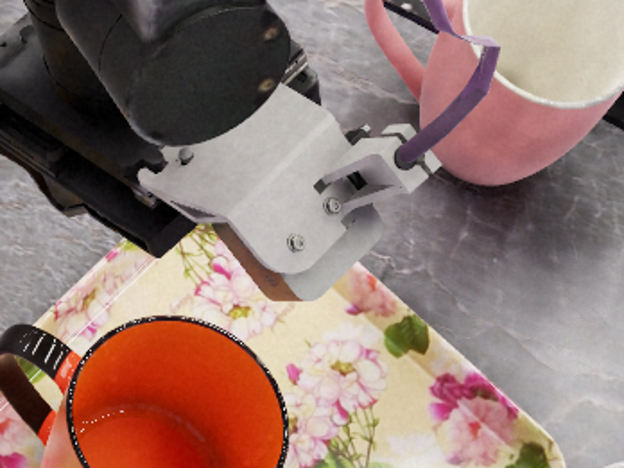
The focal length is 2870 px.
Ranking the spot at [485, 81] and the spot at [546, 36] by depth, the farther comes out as the spot at [546, 36].
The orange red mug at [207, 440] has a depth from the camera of 1.20 m.
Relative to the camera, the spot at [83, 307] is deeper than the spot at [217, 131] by 0.31 m.
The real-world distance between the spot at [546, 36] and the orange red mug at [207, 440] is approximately 0.25 m.
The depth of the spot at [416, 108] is 1.31 m.
